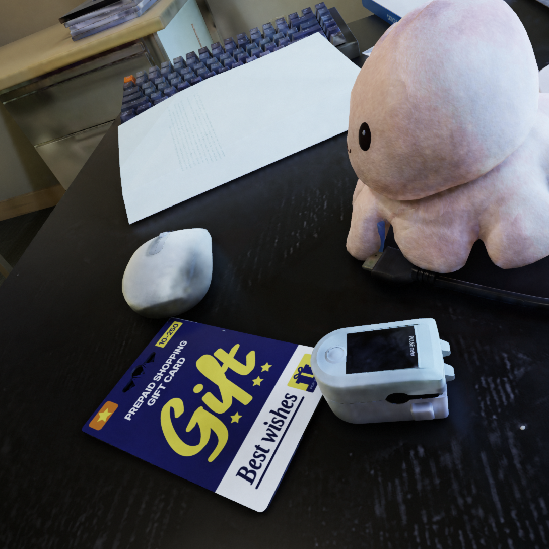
sensor-to-point at (276, 431) distance = 24.7 cm
the white computer mouse at (178, 265) depth value = 33.9 cm
straight-line distance the black cable at (384, 263) to the white paper sheet at (182, 146) = 30.6 cm
farther from lens, the black cable at (384, 263) or the white paper sheet at (182, 146) = the white paper sheet
